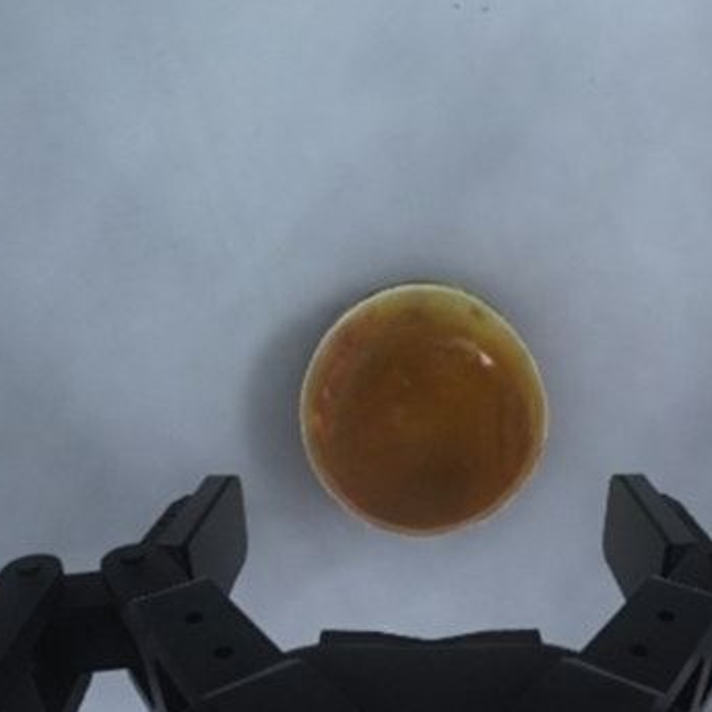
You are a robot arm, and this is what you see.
(1) I want to know how far pixel <591, 661> is from the camera. Measure in centimeters. Leave out the unit.
Solution: 6.5
(2) Can you measure pixel <698, 556> to pixel <153, 38> (centimeters)? Leave out the unit.
Solution: 25.4
(3) How far is pixel <638, 275> to pixel <133, 302> (centimeters)? Leave out the unit.
Solution: 20.5
(4) Estimate the distance between the camera and pixel <506, 611>. Measure in centimeters. Leave out the unit.
Solution: 27.9
(5) What's the depth of pixel <638, 275> in this frame (centimeters)? Leave out the unit.
Solution: 24.2
